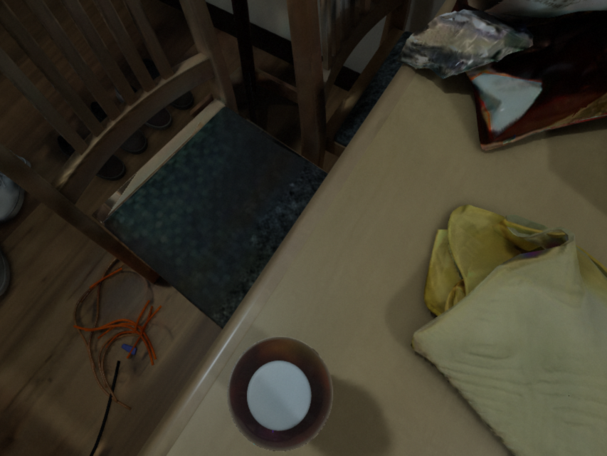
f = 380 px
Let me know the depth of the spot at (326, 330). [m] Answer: That's 0.394 metres.
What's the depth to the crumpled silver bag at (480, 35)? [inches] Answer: Looks like 17.9 inches.
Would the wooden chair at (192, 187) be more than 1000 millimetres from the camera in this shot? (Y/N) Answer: N.
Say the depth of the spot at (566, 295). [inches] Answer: 13.7 inches, roughly.
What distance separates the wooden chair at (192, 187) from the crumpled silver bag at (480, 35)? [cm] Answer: Somewhere around 55.3 centimetres.
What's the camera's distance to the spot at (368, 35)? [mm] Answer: Approximately 1235 millimetres.
